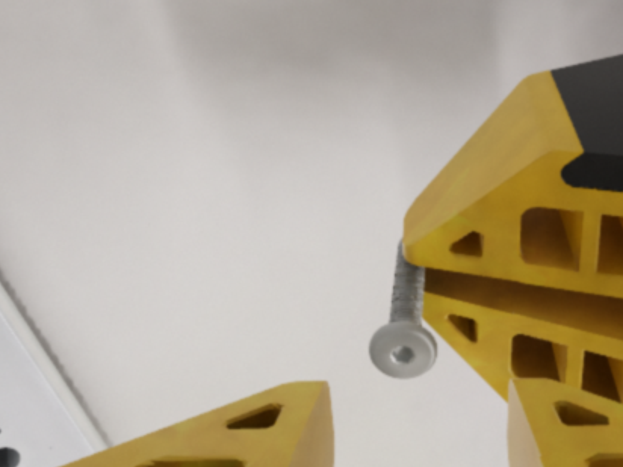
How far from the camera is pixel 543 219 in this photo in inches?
5.43

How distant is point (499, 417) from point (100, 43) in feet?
0.769

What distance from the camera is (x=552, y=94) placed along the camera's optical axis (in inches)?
5.23

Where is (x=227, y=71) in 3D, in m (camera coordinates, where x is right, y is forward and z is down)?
(-0.023, 0.223, -0.046)

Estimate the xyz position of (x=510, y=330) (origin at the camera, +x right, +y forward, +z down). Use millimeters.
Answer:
(35, 136, 17)

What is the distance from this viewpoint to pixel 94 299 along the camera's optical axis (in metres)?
0.243

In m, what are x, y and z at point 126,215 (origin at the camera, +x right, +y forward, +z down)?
(-0.052, 0.233, -0.006)

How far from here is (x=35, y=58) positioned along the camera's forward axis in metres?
0.204

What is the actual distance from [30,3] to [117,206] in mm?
60

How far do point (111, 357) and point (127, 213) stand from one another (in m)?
0.049

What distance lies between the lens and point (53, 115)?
0.212 metres

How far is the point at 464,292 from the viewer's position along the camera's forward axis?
0.461 ft

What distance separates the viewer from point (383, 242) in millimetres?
274

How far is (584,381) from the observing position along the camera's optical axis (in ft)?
0.459

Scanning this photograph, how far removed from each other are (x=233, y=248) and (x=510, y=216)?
0.457ft

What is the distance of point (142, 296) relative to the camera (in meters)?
0.248

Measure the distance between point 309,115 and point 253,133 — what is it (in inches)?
0.71
